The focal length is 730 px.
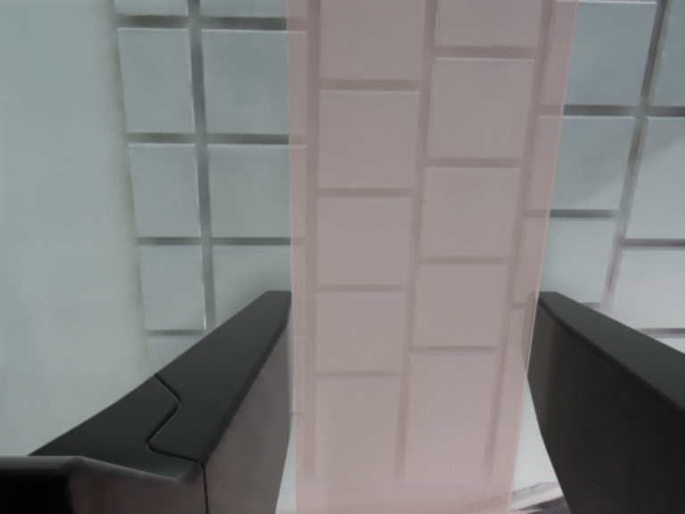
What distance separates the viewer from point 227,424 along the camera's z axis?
2.62 inches

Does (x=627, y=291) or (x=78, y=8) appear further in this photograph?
(x=627, y=291)

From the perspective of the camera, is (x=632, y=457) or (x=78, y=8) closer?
(x=632, y=457)

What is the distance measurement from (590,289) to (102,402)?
0.302 feet

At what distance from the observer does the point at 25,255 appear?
12.5cm

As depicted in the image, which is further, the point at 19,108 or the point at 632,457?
the point at 19,108

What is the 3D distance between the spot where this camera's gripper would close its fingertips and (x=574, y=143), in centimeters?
4.2

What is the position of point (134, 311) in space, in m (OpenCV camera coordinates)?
(-0.037, 0.010, 0.130)

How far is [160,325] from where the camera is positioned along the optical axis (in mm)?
130

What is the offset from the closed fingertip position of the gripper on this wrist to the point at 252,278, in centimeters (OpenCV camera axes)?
(-2.4, -0.7, 1.5)

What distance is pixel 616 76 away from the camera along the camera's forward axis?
4.56 inches

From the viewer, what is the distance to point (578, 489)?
9.1 centimetres

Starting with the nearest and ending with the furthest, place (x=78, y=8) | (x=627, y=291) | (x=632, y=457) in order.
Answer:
(x=632, y=457) < (x=78, y=8) < (x=627, y=291)

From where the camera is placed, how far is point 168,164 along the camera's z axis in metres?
0.118

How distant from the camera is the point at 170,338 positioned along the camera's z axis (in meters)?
0.132

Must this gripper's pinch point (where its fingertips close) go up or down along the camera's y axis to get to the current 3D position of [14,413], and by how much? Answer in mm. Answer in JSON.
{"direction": "down", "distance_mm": 19}

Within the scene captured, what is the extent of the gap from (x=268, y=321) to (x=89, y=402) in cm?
6.1

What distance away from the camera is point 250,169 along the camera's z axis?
4.68 inches

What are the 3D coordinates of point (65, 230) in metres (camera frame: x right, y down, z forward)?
(-0.047, -0.004, 0.123)

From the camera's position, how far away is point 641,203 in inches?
4.92

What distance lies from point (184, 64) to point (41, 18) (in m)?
0.022

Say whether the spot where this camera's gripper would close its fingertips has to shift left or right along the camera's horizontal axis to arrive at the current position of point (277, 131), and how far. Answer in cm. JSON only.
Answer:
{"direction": "left", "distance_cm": 1.8}

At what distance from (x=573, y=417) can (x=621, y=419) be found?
1.2 cm

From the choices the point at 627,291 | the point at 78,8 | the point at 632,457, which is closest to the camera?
the point at 632,457

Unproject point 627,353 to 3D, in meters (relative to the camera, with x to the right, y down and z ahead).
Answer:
(0.032, 0.011, 0.083)
